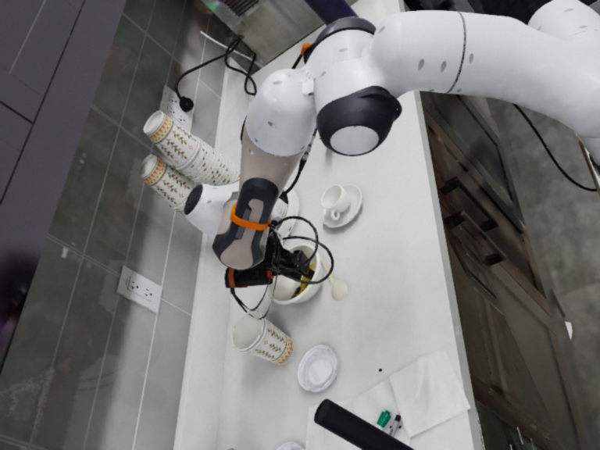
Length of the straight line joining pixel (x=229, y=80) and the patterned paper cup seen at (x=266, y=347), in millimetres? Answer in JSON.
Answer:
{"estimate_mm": 1070}
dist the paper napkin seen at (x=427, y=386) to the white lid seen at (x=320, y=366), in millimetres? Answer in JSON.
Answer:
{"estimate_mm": 261}
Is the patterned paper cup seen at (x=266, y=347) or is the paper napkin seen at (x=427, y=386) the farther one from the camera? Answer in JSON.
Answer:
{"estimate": "patterned paper cup"}
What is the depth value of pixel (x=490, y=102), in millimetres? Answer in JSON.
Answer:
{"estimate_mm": 2594}
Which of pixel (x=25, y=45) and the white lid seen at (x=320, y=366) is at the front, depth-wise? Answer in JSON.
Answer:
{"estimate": "pixel (x=25, y=45)"}
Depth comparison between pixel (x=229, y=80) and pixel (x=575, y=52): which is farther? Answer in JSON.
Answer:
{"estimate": "pixel (x=229, y=80)"}
